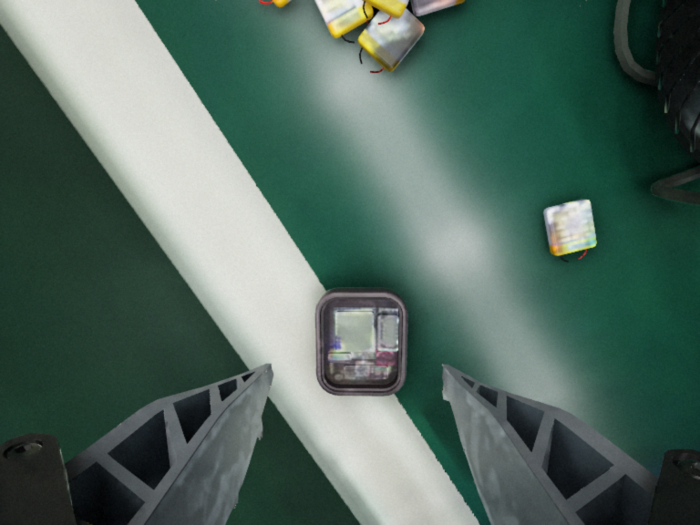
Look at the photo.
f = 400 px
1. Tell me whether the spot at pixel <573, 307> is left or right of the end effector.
right
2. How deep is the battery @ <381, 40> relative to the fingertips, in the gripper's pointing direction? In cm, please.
3.8
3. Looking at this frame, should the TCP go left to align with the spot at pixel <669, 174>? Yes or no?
No.
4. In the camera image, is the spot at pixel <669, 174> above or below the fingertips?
Above.
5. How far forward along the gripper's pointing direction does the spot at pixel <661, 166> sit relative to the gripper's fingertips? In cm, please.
4.2
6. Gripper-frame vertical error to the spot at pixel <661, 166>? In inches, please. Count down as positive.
-2.7
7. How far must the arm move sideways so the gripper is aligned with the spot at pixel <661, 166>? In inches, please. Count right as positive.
4.4
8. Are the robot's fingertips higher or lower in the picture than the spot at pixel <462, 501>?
Higher.
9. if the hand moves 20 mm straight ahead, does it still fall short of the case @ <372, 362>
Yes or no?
Yes.
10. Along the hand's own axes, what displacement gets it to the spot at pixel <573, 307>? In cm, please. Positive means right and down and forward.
(8.7, -1.3, 4.2)
